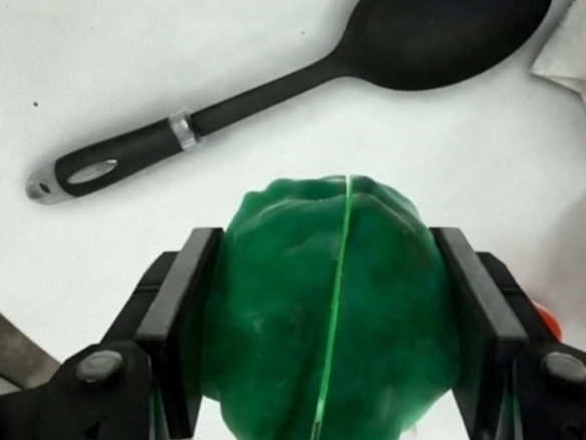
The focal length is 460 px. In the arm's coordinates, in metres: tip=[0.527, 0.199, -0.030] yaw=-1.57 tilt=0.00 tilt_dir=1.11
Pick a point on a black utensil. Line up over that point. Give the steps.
Black utensil: at (485, 6)
Spot straight below the gripper: (322, 244)
Gap right in the image ≈ 0.093 m
Gap up in the image ≈ 0.052 m
Image right, in the arm's axes = (cos(yaw), sin(yaw)) = (cos(-1.57), sin(-1.57)) = (0.001, -1.000)
Image up, in the arm's axes = (-sin(yaw), cos(yaw)) = (1.000, 0.001)
Move = gap right * image right + gap up * image up = 0.093 * (0.001, -1.000) + 0.052 * (1.000, 0.001) = (0.052, -0.093) m
Target = tip + move = (0.527, 0.199) + (0.052, -0.093) = (0.579, 0.106) m
Length of the move = sqrt(0.052^2 + (-0.093)^2) = 0.107 m
Lined up before moving (within 0.02 m)? 0.107 >= 0.02, so no
